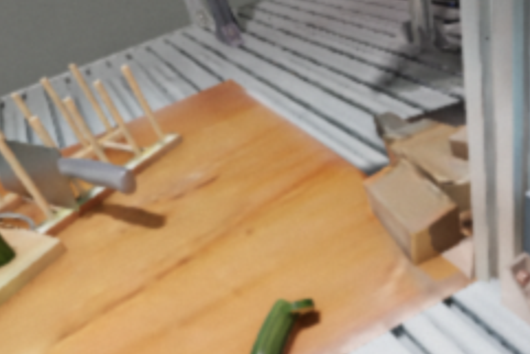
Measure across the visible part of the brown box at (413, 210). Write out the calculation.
True span ≈ 5.6 cm
Edges: (386, 230), (439, 191)
Span in pixels = √((439 − 386)² + (230 − 191)²) = 66 px
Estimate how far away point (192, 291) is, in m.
0.432
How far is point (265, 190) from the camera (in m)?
0.534
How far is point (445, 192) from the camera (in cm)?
41.4
